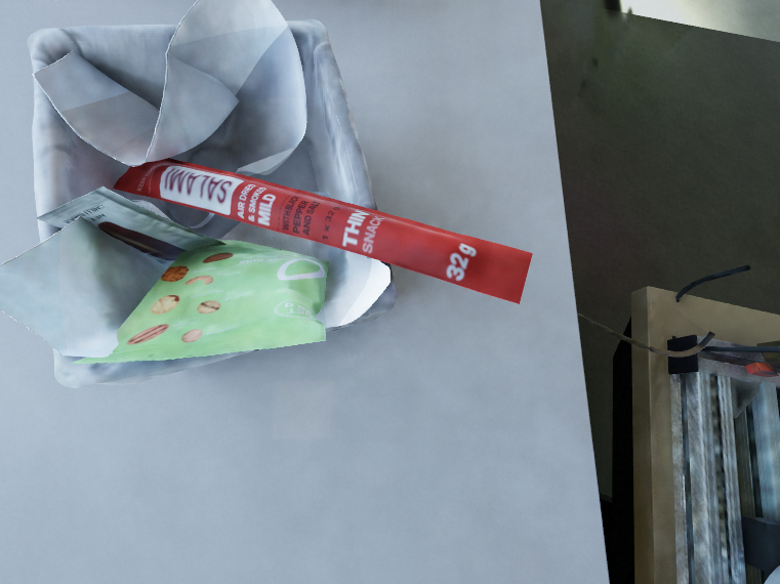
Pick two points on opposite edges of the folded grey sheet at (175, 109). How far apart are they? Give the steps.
Actual span ≈ 11.6 cm
Edge pixels: (90, 144), (300, 60)
Apparent span = √((300 - 90)² + (144 - 60)²) = 226 px
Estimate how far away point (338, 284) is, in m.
0.20
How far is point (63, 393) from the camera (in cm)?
23.0
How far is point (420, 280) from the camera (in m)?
0.29
